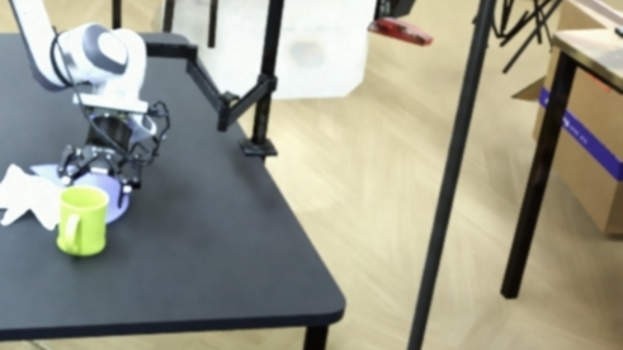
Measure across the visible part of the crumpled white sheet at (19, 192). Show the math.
Physical size ≈ 10.2 cm
Edges: (6, 224), (27, 175)
Size in pixels = √((27 - 6)² + (224 - 175)²) = 53 px
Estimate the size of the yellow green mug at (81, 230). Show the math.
Physical size ≈ 12.6 cm
Edges: (81, 255), (83, 186)
Size in pixels = √((83 - 81)² + (255 - 186)²) = 69 px
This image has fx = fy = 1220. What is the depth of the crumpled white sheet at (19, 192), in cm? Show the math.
Depth = focal length × physical size / size in pixels = 1220 × 10.2 / 53 = 234.8 cm
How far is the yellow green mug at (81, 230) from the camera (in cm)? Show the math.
Depth = focal length × physical size / size in pixels = 1220 × 12.6 / 69 = 222.8 cm
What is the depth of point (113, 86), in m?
2.222
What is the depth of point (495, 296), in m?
3.512
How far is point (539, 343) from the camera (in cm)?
331.2
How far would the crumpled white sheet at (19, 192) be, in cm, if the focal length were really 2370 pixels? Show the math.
Depth = focal length × physical size / size in pixels = 2370 × 10.2 / 53 = 456.1 cm
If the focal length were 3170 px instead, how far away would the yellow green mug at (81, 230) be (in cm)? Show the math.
Depth = focal length × physical size / size in pixels = 3170 × 12.6 / 69 = 578.9 cm
